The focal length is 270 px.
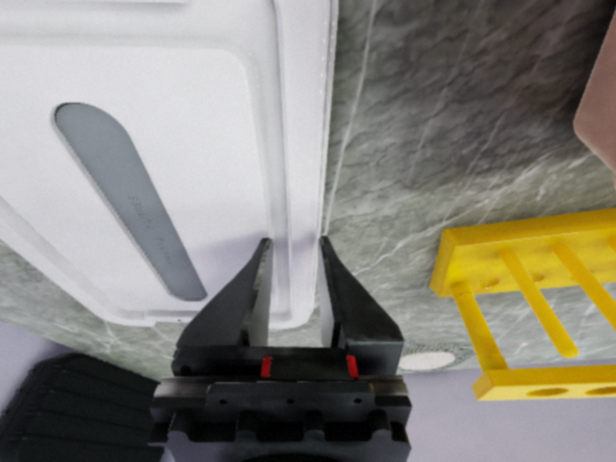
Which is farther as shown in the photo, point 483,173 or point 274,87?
point 483,173

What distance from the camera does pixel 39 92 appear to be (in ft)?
0.351

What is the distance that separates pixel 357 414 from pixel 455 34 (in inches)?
5.72

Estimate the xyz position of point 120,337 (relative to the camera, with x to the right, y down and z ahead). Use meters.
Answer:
(-0.246, 0.140, 0.347)

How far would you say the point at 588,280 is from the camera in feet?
0.540

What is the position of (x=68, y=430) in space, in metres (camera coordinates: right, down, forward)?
(-0.315, 0.262, 0.345)

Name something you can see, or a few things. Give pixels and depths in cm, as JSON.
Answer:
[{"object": "yellow test tube rack", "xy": [554, 245], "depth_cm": 18.5}]

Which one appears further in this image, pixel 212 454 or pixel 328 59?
pixel 328 59

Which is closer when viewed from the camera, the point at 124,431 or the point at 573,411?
the point at 573,411

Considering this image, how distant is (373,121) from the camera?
137 mm

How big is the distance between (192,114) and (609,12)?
0.551 feet

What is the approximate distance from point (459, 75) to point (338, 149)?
62 millimetres

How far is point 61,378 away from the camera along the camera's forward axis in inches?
13.72

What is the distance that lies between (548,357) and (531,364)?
3.1 centimetres

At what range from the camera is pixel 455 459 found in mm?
373

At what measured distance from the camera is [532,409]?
385 mm

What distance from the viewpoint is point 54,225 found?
0.165 metres

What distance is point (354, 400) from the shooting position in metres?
0.082
